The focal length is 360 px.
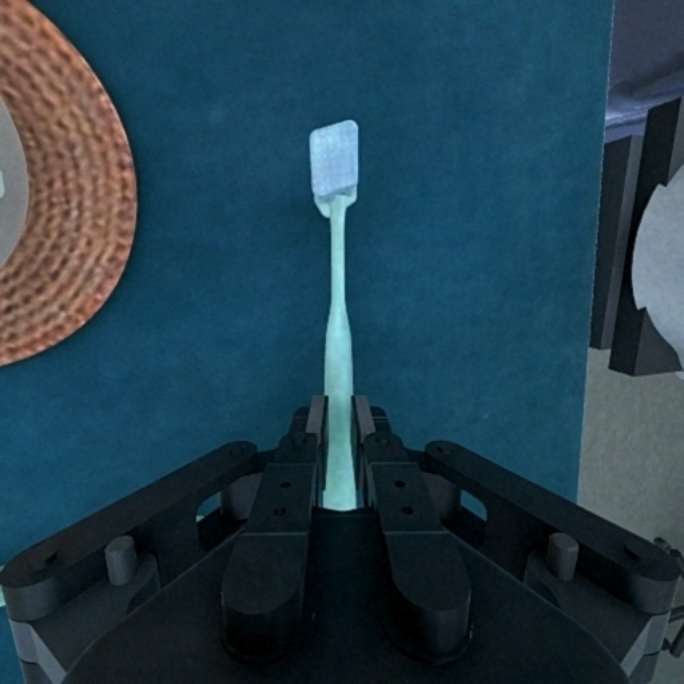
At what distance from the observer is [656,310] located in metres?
0.235

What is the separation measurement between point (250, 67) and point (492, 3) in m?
0.132

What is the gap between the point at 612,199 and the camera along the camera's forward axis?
244 millimetres

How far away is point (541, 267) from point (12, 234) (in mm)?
259

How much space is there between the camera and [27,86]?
0.145 metres

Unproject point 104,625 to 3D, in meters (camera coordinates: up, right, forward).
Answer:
(-0.050, -0.042, 0.064)

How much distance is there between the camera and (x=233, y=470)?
0.099 metres

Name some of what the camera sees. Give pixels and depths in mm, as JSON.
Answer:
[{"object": "light green toothbrush", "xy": [330, 202], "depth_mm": 139}]

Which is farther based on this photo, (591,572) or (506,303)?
(506,303)

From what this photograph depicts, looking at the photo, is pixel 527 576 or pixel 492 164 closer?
pixel 527 576

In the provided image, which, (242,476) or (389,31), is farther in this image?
(389,31)

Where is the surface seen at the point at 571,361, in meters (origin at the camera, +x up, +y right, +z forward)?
(-0.014, 0.160, 0.253)

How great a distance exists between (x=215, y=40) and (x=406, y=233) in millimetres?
125

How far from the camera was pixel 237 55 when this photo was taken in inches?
6.51

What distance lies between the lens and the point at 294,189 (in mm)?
184

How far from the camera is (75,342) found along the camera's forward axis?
174mm

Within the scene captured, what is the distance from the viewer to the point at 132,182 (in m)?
0.161

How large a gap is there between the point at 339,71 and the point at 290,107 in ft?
0.100
